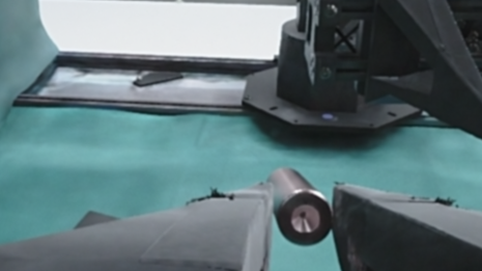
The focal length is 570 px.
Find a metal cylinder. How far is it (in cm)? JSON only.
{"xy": [301, 213], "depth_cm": 12.4}
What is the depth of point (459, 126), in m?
0.211
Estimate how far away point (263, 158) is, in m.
0.586
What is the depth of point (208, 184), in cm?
53.9
